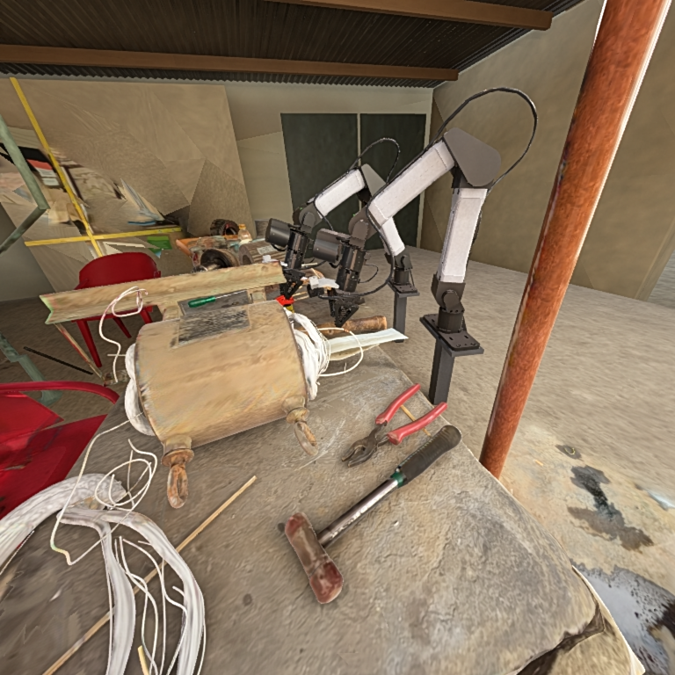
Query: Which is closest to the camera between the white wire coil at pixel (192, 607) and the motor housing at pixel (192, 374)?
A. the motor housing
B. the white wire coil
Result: B
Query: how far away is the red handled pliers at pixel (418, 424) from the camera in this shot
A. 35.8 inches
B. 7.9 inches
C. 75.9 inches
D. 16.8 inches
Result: D
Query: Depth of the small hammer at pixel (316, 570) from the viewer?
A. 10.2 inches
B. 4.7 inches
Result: A
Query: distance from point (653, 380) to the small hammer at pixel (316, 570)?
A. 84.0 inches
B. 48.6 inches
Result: B
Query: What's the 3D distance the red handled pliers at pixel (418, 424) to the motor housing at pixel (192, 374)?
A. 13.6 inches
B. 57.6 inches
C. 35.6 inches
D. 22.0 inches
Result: A
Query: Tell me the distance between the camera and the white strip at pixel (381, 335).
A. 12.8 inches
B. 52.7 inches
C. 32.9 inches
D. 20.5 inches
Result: D
